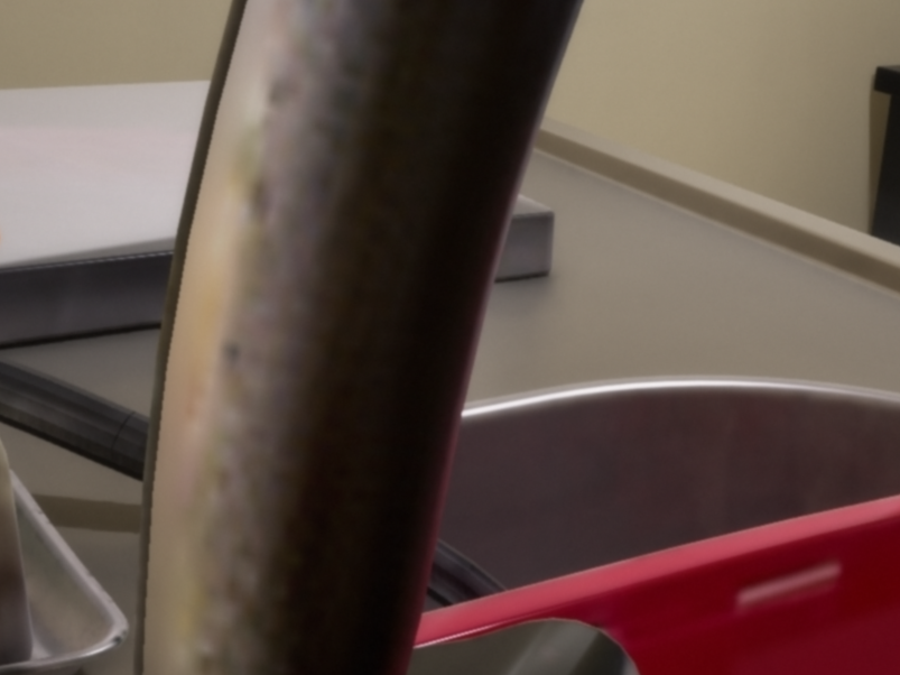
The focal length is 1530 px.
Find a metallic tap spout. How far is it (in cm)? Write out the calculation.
Pixel: (456, 6)
Opposite edges: (173, 253), (478, 343)
Span in the image = √((478 − 173)² + (343 − 253)²) = 318 px
Actual span ≈ 1.7 cm
Depth = focal length × actual span ÷ span in the image = 1530 × 1.7 ÷ 318 = 8.2 cm
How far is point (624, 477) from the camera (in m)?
0.572
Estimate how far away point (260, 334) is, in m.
0.080
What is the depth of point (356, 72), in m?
0.077
